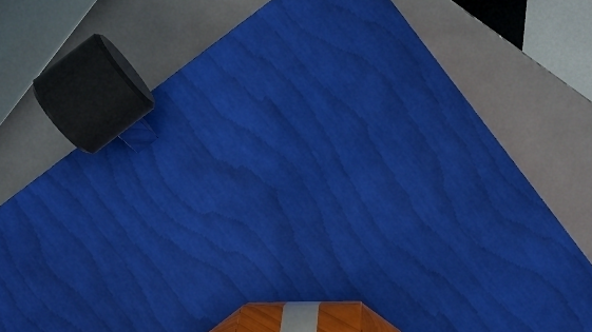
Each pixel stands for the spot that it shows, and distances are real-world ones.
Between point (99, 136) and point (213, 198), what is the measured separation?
1.27 inches

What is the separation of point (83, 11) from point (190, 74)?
0.315 ft

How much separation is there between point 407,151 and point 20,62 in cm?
12.9

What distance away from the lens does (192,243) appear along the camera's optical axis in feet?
0.710

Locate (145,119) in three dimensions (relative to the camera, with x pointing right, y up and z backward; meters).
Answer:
(-0.035, 0.011, -0.218)

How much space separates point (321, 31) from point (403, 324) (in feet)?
0.230

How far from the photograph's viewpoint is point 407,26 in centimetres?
21.4

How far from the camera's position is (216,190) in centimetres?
21.6

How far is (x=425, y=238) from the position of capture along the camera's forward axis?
0.212 meters

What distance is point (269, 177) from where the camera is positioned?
8.49 inches

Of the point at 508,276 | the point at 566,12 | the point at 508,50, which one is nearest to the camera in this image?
the point at 508,276

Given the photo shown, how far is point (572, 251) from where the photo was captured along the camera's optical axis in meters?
0.210

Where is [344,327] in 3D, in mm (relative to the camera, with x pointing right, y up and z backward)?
(9, -31, -178)

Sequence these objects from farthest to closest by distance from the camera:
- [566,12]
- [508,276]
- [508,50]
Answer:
1. [566,12]
2. [508,50]
3. [508,276]

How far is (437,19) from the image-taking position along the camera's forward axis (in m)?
0.303

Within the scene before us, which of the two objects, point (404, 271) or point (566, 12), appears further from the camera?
point (566, 12)

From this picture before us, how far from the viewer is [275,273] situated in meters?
0.215

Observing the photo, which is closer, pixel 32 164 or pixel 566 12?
pixel 32 164

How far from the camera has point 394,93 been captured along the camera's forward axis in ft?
0.702

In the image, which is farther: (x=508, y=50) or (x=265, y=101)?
(x=508, y=50)

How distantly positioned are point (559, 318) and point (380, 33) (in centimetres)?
7.7

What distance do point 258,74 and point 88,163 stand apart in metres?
0.045

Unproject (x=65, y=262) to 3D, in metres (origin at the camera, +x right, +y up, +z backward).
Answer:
(-0.053, -0.023, -0.219)
